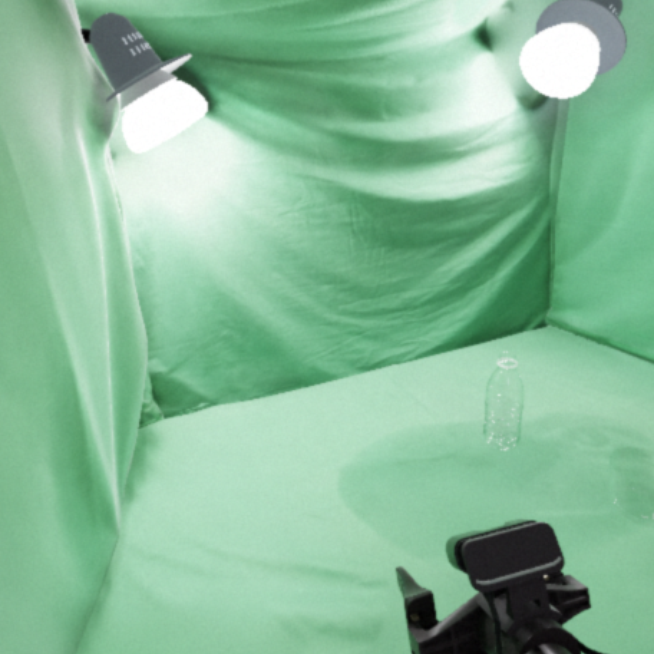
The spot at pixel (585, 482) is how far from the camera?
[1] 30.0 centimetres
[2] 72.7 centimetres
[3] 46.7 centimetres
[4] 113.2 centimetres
[2]
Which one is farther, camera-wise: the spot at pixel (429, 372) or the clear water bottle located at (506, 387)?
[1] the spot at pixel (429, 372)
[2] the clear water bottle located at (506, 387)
[1]
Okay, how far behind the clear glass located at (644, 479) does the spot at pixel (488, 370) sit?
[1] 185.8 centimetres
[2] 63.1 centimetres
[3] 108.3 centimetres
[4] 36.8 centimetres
[4]
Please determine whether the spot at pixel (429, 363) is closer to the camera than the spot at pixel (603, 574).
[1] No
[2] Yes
[1]
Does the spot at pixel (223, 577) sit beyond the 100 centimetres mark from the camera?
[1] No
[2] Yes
[1]
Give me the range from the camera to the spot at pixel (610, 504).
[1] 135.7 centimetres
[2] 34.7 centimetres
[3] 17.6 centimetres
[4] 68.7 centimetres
[4]
